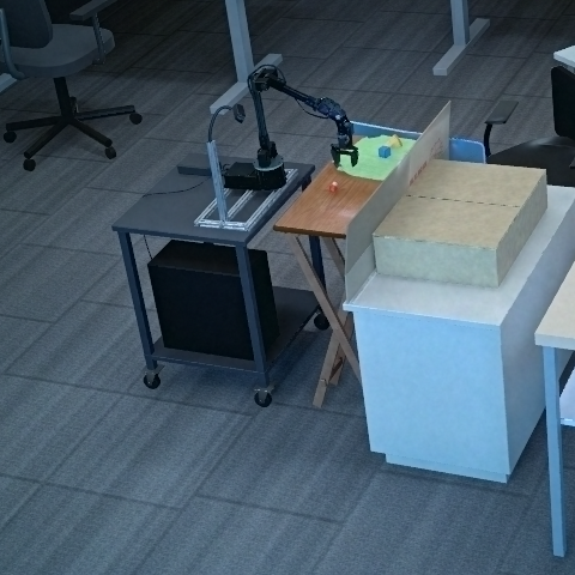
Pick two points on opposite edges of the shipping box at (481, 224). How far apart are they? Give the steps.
Real size ≈ 44.5 cm
Edges: (388, 214), (532, 230)
Size in pixels = √((532 − 388)² + (230 − 214)²) = 145 px
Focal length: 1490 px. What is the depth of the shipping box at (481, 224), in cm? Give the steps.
Distance = focal length × real size ÷ size in pixels = 1490 × 44.5 ÷ 145 = 457.3 cm
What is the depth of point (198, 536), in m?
4.398
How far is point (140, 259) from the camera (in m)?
5.878
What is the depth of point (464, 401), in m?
4.339
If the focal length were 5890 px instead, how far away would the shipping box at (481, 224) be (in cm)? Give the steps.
Distance = focal length × real size ÷ size in pixels = 5890 × 44.5 ÷ 145 = 1807.6 cm
